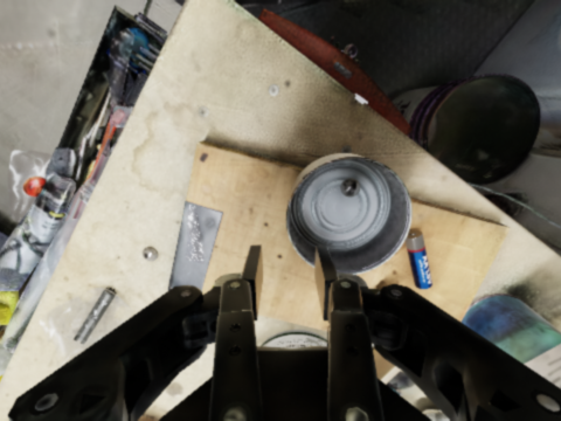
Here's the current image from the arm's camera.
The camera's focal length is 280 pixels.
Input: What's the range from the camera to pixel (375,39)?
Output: 99.1 cm
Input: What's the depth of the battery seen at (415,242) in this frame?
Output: 21.7 cm
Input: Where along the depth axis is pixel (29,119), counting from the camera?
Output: 112.2 cm
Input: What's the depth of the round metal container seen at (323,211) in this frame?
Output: 22.1 cm
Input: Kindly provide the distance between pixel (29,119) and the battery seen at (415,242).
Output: 147.8 cm
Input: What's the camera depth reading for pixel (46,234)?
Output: 40.8 cm
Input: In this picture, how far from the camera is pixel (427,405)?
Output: 29.9 cm
